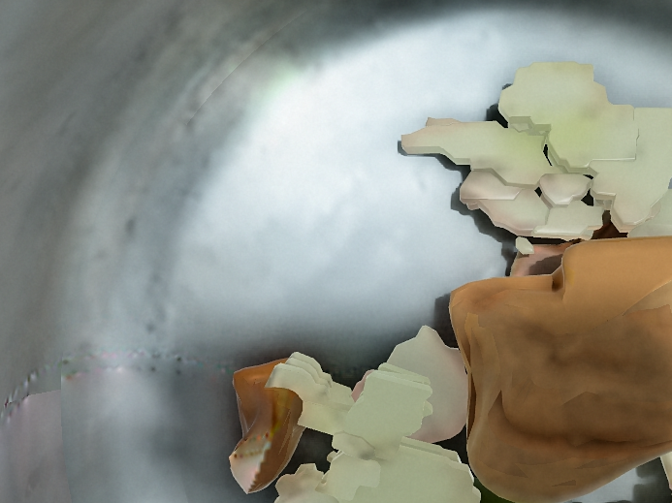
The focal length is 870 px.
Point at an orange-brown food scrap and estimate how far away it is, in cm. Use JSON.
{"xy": [260, 429], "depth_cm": 19.2}
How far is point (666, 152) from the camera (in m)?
0.18
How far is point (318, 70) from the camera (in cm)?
20.2
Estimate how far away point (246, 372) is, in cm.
20.0
